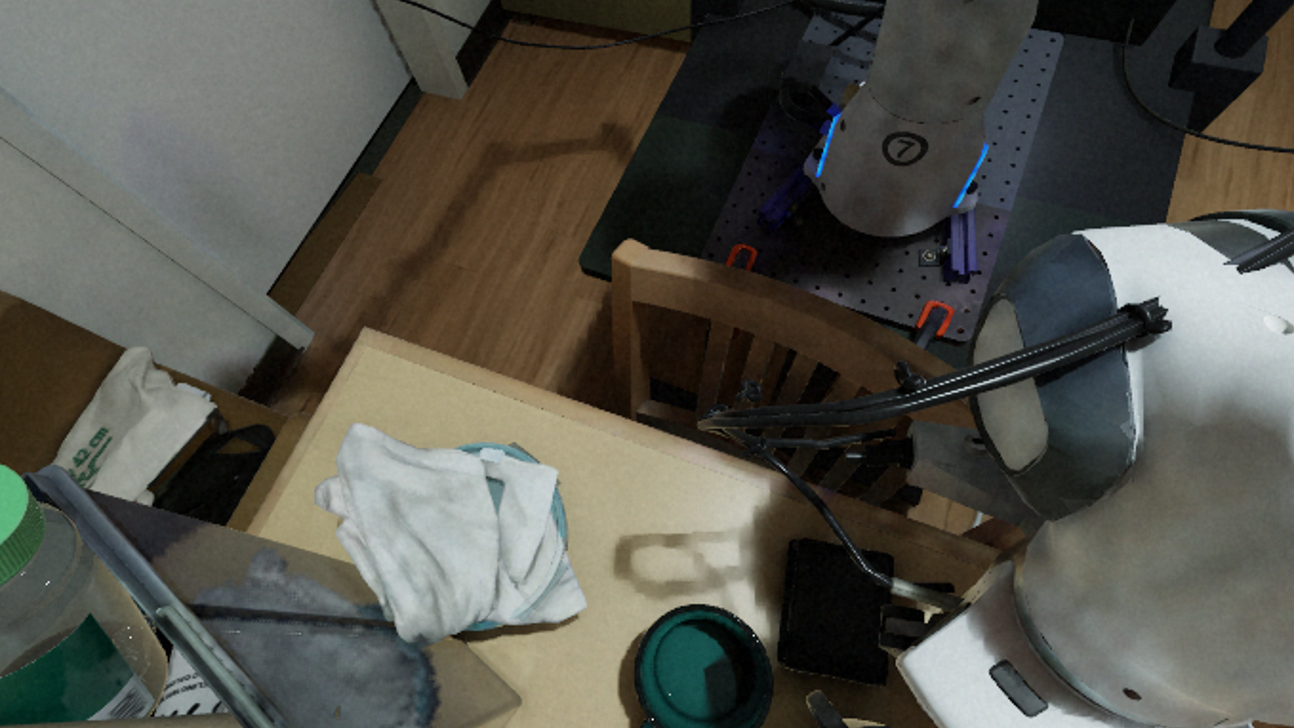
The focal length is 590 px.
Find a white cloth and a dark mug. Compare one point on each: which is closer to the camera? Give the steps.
White cloth: at (431, 587), depth ~ 45.3 cm
Dark mug: at (707, 664), depth ~ 52.7 cm
Depths: 45.3 < 52.7
Answer: white cloth
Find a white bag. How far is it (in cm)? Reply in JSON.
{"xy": [138, 431], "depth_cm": 90.1}
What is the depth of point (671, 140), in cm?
78.7
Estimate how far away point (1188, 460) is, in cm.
16.9
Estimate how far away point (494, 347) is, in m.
1.569
